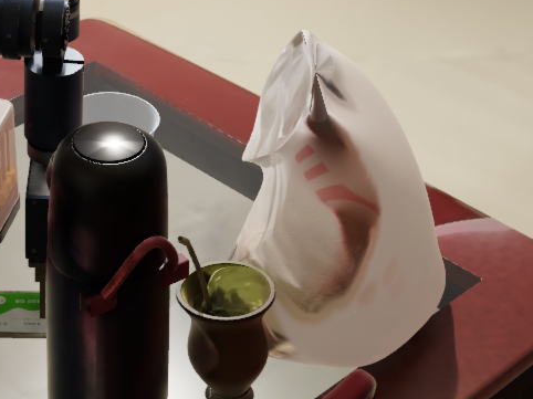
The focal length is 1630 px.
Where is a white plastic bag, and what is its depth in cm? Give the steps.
Location: (312, 143)
Edge pixels: (266, 80), (384, 358)
Size in pixels = √((384 − 266)² + (358 − 80)²) = 302 px
Physical size ≈ 30.9 cm
Depth = focal length × physical size ÷ size in pixels = 1630 × 30.9 ÷ 302 = 166.8 cm
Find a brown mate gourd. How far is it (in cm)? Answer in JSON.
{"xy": [229, 346], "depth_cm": 155.3}
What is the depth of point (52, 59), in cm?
152.3
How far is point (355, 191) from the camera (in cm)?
158.1
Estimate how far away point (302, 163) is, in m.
1.581
